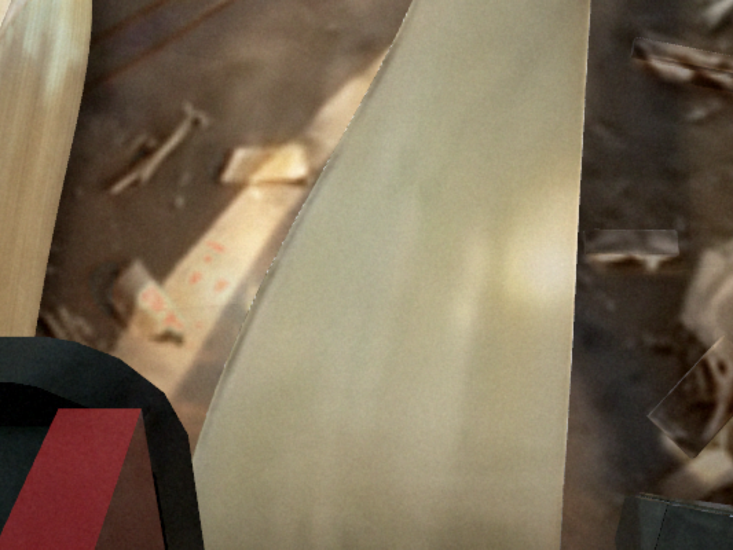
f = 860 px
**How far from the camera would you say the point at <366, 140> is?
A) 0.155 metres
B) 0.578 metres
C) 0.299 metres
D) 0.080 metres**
A

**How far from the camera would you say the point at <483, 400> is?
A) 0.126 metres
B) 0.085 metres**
A

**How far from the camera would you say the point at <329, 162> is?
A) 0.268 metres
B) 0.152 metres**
B

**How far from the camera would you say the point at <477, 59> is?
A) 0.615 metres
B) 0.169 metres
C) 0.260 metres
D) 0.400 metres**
B

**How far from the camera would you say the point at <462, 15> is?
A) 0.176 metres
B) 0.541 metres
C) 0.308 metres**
A

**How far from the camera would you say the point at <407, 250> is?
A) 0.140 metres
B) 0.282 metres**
A

